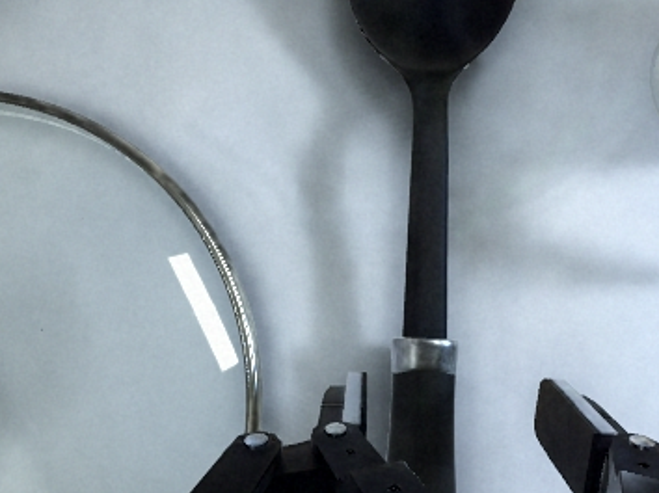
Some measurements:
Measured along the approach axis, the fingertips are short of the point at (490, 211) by 2 inches.
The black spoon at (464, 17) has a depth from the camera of 8 inches.
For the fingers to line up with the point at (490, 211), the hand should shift 1 inch to the right.
